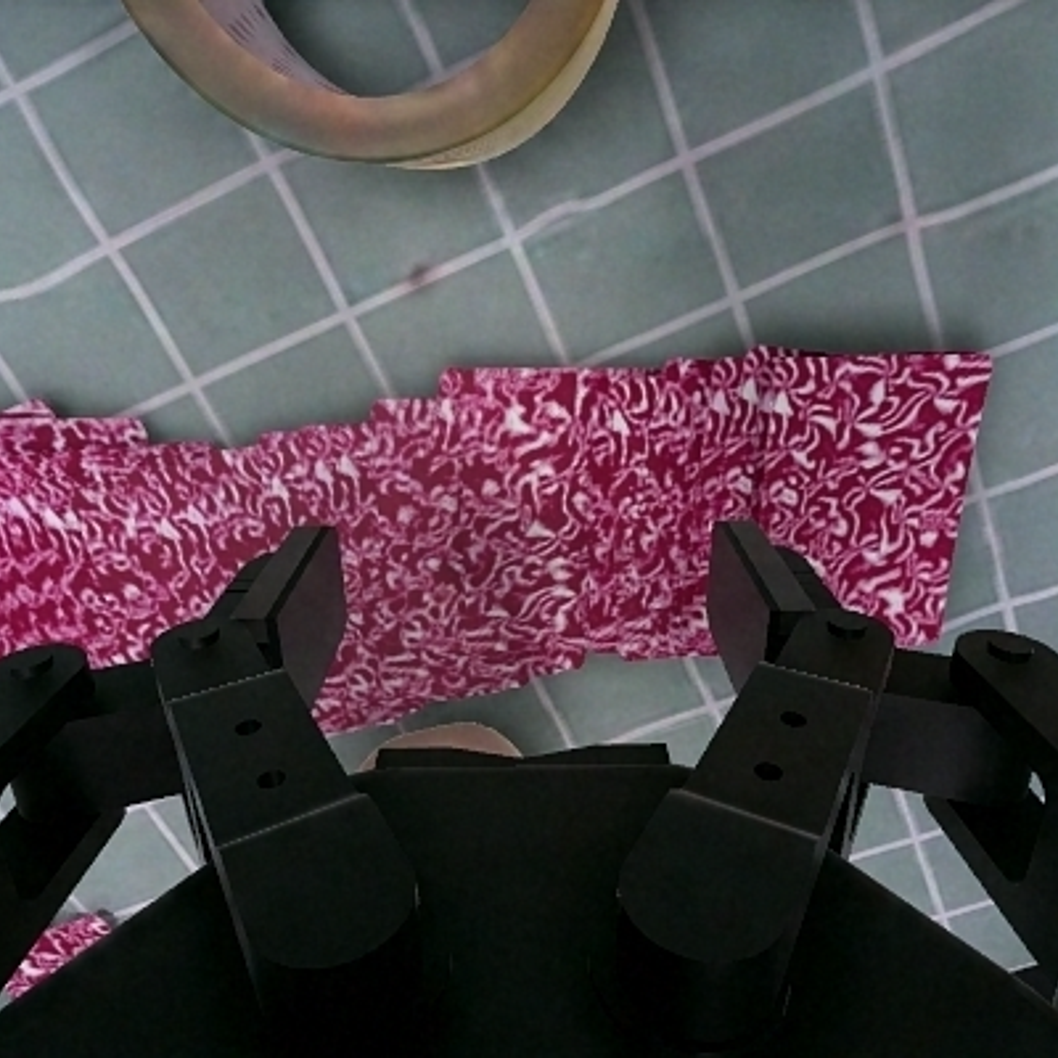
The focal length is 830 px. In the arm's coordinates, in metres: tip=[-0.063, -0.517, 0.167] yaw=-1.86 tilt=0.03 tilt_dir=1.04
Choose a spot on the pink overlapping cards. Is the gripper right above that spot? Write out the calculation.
Pink overlapping cards: pixel (628, 569)
Spot straight below the gripper: (536, 442)
Gap right in the picture ≈ 0.026 m
Gap up in the picture ≈ -0.039 m
Picture right, in the arm's axes = (cos(yaw), sin(yaw)) = (cos(-1.86), sin(-1.86)) = (-0.285, -0.958)
Picture up, in the arm's axes = (-sin(yaw), cos(yaw)) = (0.958, -0.285)
Move = gap right × picture right + gap up × picture up = 0.026 × (-0.285, -0.958) + (-0.039) × (0.958, -0.285) = (-0.045, -0.014) m
New position = tip + move = (-0.063, -0.517) + (-0.045, -0.014) = (-0.108, -0.531) m
Distance to move = √((-0.045)² + (-0.014)²) = 0.047 m
Lined up (within 0.02 m)? 0.047 ≥ 0.02, so no
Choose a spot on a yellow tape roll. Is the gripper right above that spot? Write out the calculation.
Yellow tape roll: pixel (255, 96)
Spot straight below the gripper: (536, 442)
Gap right in the picture ≈ -0.051 m
Gap up in the picture ≈ 0.082 m
Picture right, in the arm's axes = (cos(yaw), sin(yaw)) = (cos(-1.86), sin(-1.86)) = (-0.285, -0.958)
Picture up, in the arm's axes = (-sin(yaw), cos(yaw)) = (0.958, -0.285)
Move = gap right × picture right + gap up × picture up = -0.051 × (-0.285, -0.958) + 0.082 × (0.958, -0.285) = (0.093, 0.025) m
New position = tip + move = (-0.063, -0.517) + (0.093, 0.025) = (0.030, -0.492) m
Distance to move = √(0.093² + 0.025²) = 0.096 m
Lined up (within 0.02 m)? 0.096 ≥ 0.02, so no
